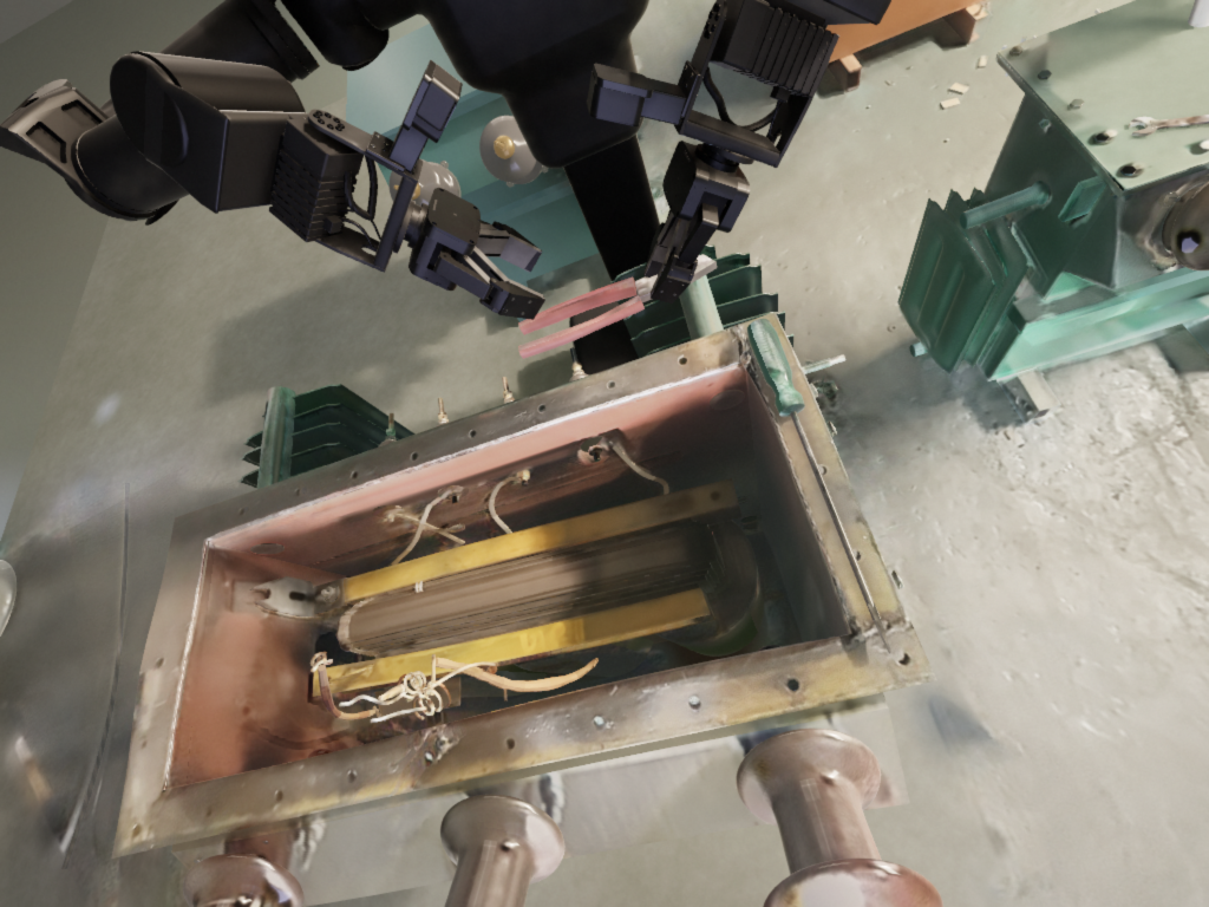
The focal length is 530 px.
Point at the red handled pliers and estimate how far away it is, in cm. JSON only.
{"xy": [564, 337], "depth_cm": 57.6}
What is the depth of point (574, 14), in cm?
61.1
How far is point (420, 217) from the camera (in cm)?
48.1
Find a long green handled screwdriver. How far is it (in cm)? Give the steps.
Location: (788, 406)
Edges: (756, 320), (889, 653)
Span in the image = sqrt((889 - 756)^2 + (653 - 320)^2) = 359 px
Real span ≈ 37.7 cm
Distance from the camera = focal length * real span / span in the image = 530 * 37.7 / 359 = 55.7 cm
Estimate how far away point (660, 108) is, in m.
0.432
